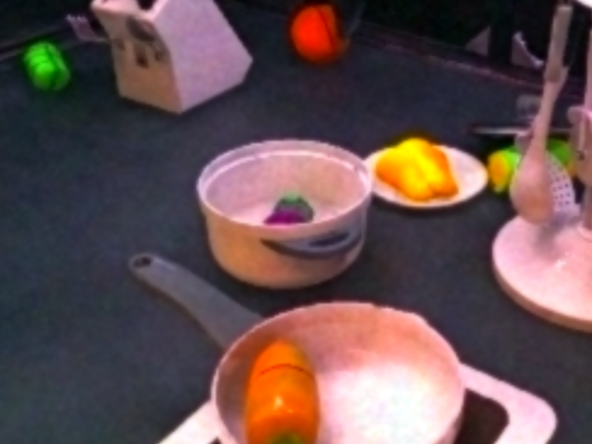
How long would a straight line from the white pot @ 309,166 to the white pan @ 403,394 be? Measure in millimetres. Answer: about 240 mm
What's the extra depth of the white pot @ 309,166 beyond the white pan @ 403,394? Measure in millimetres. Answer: about 198 mm
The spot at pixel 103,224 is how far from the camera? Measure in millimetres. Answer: about 676 mm
